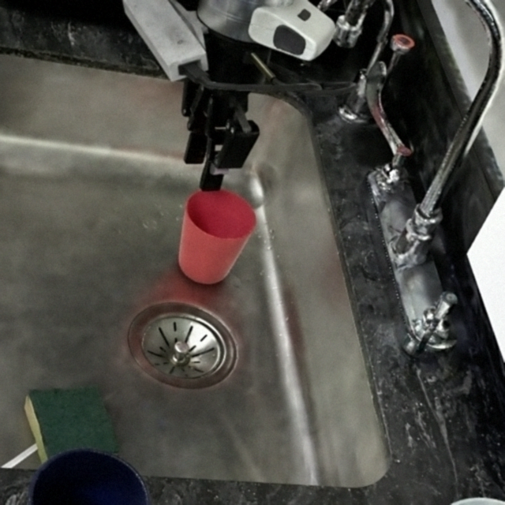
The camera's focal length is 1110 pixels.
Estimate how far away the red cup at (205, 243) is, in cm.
121.5
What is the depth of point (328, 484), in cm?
104.1
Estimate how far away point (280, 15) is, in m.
1.03
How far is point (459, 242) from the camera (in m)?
1.10
